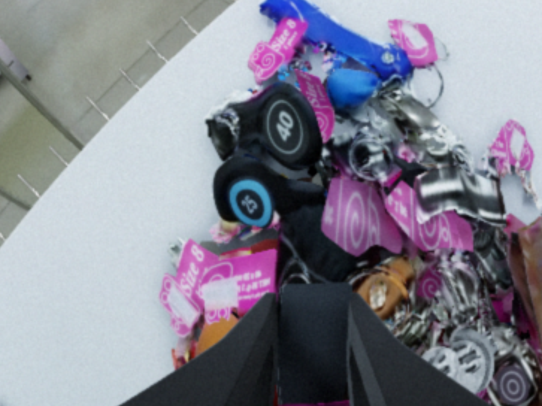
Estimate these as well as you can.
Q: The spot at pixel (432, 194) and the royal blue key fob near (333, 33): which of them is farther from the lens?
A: The royal blue key fob near (333, 33), by depth.
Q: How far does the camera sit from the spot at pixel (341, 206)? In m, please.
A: Maybe 0.180 m.
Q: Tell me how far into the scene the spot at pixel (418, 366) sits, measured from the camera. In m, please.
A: Approximately 0.068 m.
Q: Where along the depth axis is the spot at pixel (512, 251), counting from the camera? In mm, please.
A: About 157 mm from the camera.
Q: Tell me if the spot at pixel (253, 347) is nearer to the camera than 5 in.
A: Yes.
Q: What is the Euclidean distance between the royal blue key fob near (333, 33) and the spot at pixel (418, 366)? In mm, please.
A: They're about 223 mm apart.
